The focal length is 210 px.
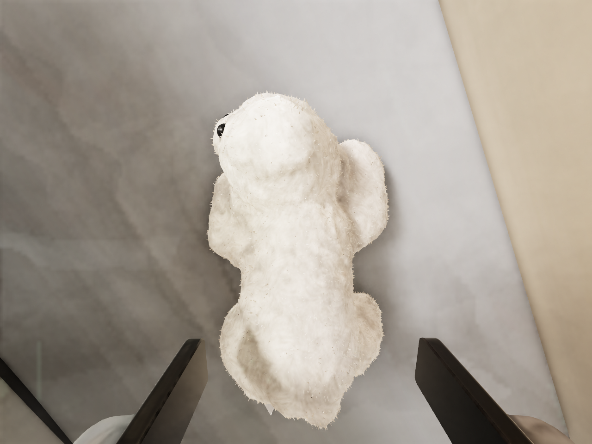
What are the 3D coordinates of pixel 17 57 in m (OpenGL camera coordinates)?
(-0.181, 0.107, -0.137)

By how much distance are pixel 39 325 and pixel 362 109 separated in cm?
30.8

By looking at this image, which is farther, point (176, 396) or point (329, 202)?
point (329, 202)

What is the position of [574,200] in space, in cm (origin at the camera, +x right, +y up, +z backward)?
(15.5, 1.2, -11.7)

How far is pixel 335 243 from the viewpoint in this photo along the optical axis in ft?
0.314

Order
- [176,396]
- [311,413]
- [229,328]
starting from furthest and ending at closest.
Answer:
1. [229,328]
2. [311,413]
3. [176,396]

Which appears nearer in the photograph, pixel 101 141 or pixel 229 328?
pixel 229 328

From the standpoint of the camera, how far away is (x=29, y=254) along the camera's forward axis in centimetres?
16.2

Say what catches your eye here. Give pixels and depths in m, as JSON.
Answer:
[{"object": "white plush toy", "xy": [275, 163], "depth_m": 0.076}]

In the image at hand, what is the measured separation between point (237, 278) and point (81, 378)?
16.9 centimetres

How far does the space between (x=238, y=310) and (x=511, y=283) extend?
21.9 centimetres

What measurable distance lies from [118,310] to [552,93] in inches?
12.28

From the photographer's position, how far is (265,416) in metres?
0.196

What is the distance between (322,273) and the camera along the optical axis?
9.1 centimetres

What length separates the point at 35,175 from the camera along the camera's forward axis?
0.496ft

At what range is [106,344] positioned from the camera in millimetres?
178

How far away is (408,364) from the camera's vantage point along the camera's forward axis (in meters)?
0.189

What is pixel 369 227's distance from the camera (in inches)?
4.86
